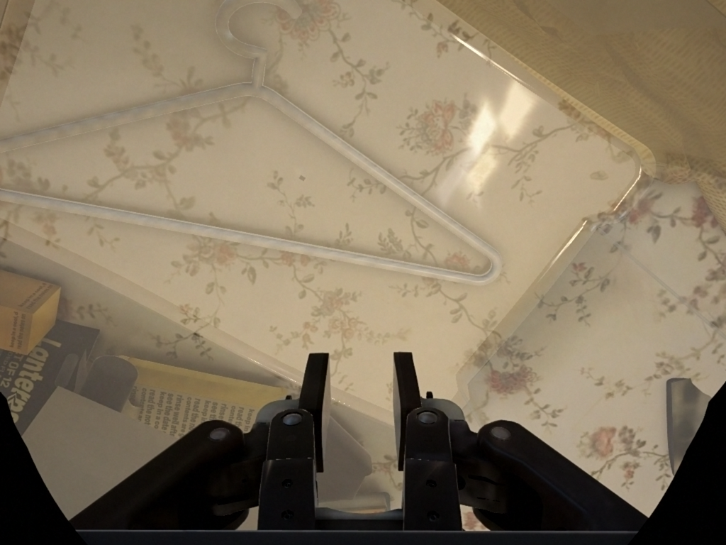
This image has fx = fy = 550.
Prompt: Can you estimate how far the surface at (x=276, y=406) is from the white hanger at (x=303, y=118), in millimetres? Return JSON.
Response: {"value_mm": 264}

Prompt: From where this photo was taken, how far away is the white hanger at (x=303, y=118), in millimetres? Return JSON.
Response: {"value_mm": 382}

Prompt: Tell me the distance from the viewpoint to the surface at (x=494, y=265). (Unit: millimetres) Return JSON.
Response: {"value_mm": 436}

